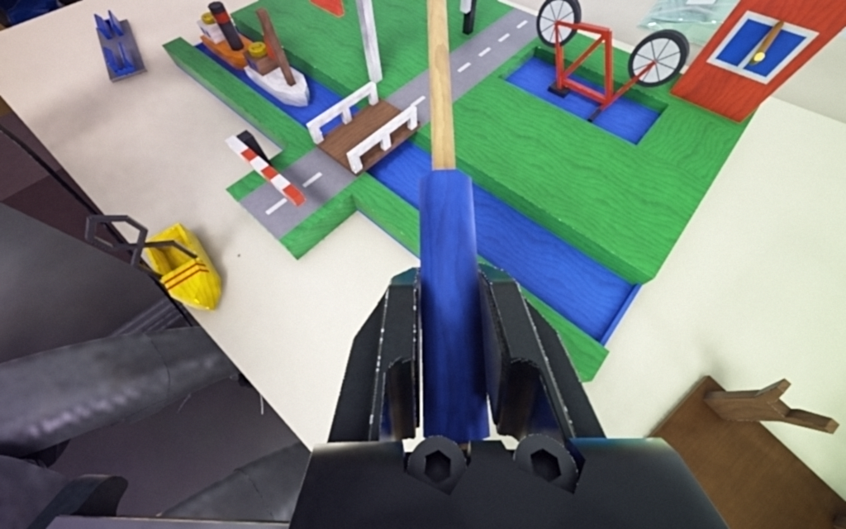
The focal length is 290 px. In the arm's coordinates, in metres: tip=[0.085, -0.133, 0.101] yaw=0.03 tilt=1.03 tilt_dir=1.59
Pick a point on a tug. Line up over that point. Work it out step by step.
Tug: pixel (225, 30)
Where the gripper would land: (436, 342)
Gap right in the image ≈ -0.238 m
Gap up in the image ≈ 0.357 m
Image right, in the arm's axes = (cos(yaw), sin(yaw)) = (cos(0.03), sin(0.03)) = (1.000, 0.030)
Image up, in the arm's axes = (-sin(yaw), cos(yaw)) = (-0.030, 1.000)
Move = gap right · image right + gap up · image up = -0.238 · (1.000, 0.030) + 0.357 · (-0.030, 1.000) = (-0.249, 0.350) m
Goal = tip + move = (0.085, -0.133) + (-0.249, 0.350) = (-0.164, 0.217) m
Length of the move = √((-0.249)² + 0.350²) = 0.430 m
Lined up before the move (within 0.02 m)? 0.430 ≥ 0.02, so no
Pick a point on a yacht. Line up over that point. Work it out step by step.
Yacht: pixel (266, 75)
Where the gripper would land: (436, 342)
Gap right in the image ≈ -0.190 m
Gap up in the image ≈ 0.306 m
Image right, in the arm's axes = (cos(yaw), sin(yaw)) = (cos(0.03), sin(0.03)) = (1.000, 0.030)
Image up, in the arm's axes = (-sin(yaw), cos(yaw)) = (-0.030, 1.000)
Move = gap right · image right + gap up · image up = -0.190 · (1.000, 0.030) + 0.306 · (-0.030, 1.000) = (-0.199, 0.300) m
Goal = tip + move = (0.085, -0.133) + (-0.199, 0.300) = (-0.114, 0.167) m
Length of the move = √((-0.199)² + 0.300²) = 0.360 m
Lined up before the move (within 0.02 m)? 0.360 ≥ 0.02, so no
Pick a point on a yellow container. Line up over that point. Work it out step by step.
Yellow container: pixel (176, 253)
Where the gripper would land: (436, 342)
Gap right in the image ≈ -0.233 m
Gap up in the image ≈ 0.082 m
Image right, in the arm's axes = (cos(yaw), sin(yaw)) = (cos(0.03), sin(0.03)) = (1.000, 0.030)
Image up, in the arm's axes = (-sin(yaw), cos(yaw)) = (-0.030, 1.000)
Move = gap right · image right + gap up · image up = -0.233 · (1.000, 0.030) + 0.082 · (-0.030, 1.000) = (-0.235, 0.075) m
Goal = tip + move = (0.085, -0.133) + (-0.235, 0.075) = (-0.150, -0.058) m
Length of the move = √((-0.235)² + 0.075²) = 0.247 m
Lined up before the move (within 0.02 m)? 0.247 ≥ 0.02, so no
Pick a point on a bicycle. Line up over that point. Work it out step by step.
Bicycle: pixel (671, 48)
Where the gripper would land: (436, 342)
Gap right in the image ≈ 0.204 m
Gap up in the image ≈ 0.225 m
Image right, in the arm's axes = (cos(yaw), sin(yaw)) = (cos(0.03), sin(0.03)) = (1.000, 0.030)
Image up, in the arm's axes = (-sin(yaw), cos(yaw)) = (-0.030, 1.000)
Move = gap right · image right + gap up · image up = 0.204 · (1.000, 0.030) + 0.225 · (-0.030, 1.000) = (0.197, 0.231) m
Goal = tip + move = (0.085, -0.133) + (0.197, 0.231) = (0.282, 0.098) m
Length of the move = √(0.197² + 0.231²) = 0.304 m
Lined up before the move (within 0.02 m)? 0.304 ≥ 0.02, so no
